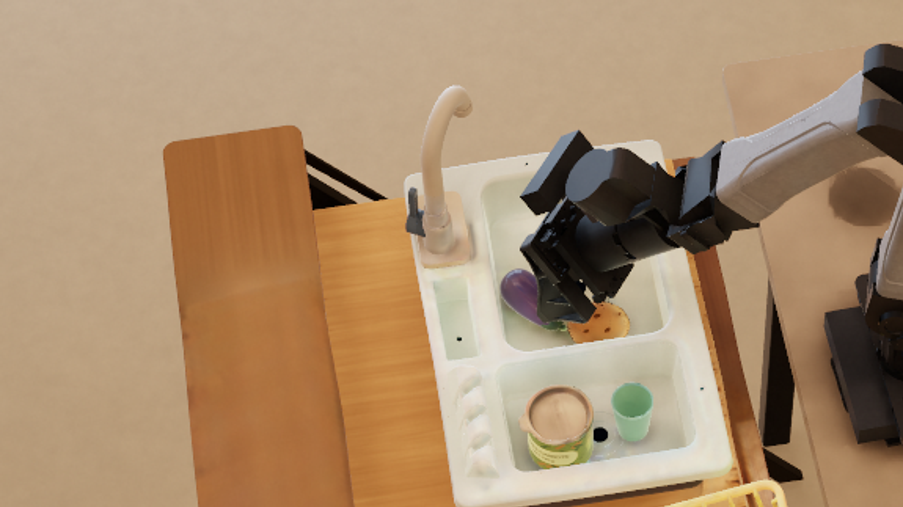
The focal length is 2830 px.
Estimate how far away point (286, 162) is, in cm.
282.4
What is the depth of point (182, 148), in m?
2.835
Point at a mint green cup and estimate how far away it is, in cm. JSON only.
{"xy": [636, 424], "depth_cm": 268.5}
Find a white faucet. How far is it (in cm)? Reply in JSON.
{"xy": [421, 225], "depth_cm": 274.7}
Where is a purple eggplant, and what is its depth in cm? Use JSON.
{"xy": [523, 300], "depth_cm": 277.6}
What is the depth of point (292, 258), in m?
2.762
